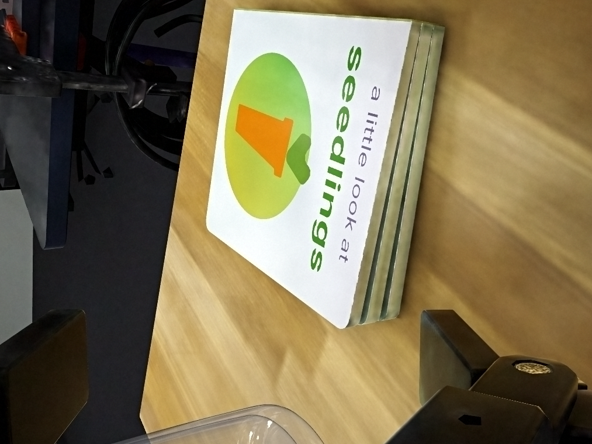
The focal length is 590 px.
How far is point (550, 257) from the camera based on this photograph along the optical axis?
0.14 m

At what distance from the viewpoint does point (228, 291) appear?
0.958 ft

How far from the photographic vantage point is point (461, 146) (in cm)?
16.1

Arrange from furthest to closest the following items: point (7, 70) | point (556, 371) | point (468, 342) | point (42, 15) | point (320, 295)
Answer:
point (42, 15), point (7, 70), point (320, 295), point (468, 342), point (556, 371)

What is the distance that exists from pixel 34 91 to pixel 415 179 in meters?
0.31

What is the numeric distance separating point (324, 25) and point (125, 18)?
1.026 feet

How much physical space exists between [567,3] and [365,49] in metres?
0.06

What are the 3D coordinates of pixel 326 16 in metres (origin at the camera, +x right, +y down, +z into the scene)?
(0.010, -0.064, 0.183)

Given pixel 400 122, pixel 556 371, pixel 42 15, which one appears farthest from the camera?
pixel 42 15

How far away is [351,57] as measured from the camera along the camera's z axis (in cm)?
17.3

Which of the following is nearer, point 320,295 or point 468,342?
point 468,342

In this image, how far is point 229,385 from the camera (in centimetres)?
30.2

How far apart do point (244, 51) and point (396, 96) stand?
86 mm

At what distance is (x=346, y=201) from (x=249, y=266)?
10.4 centimetres

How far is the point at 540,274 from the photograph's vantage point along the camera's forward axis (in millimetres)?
144

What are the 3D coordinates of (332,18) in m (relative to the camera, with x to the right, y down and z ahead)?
(0.011, -0.062, 0.181)

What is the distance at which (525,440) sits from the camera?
2.21 inches

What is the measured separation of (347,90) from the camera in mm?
175

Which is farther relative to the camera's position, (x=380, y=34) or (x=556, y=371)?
(x=380, y=34)

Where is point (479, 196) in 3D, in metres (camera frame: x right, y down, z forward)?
(0.049, -0.007, 0.157)

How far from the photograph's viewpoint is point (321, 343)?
0.23 meters

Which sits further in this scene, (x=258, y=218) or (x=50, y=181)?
(x=50, y=181)

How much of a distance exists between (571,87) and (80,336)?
122mm
